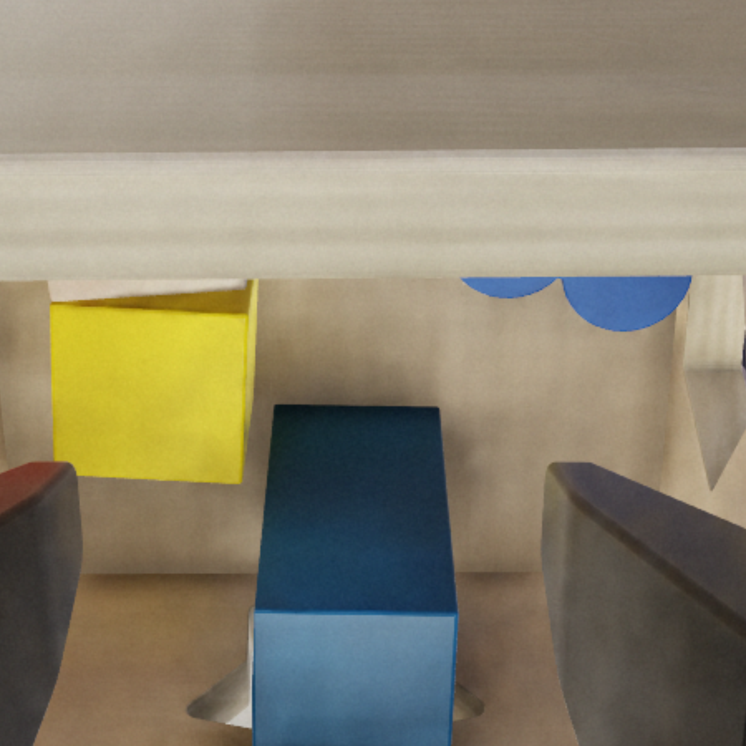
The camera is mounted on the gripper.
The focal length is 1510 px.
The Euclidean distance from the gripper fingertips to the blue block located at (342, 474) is 11.2 centimetres.
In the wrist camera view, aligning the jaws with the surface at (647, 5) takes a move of 3.4 centimetres right and 3.6 centimetres up.
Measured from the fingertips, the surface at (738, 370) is 13.8 centimetres away.
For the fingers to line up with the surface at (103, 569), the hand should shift 4.3 centimetres left.
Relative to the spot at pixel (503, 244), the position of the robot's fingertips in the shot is lower.
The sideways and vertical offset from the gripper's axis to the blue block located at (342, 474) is 0.2 centimetres right and 5.6 centimetres down.
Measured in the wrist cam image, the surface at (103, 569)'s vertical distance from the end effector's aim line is 9.1 centimetres down.
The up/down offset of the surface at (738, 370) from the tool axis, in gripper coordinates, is 4.4 centimetres down.
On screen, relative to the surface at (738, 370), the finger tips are lower.
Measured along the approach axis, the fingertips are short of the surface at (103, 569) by 12.1 centimetres.
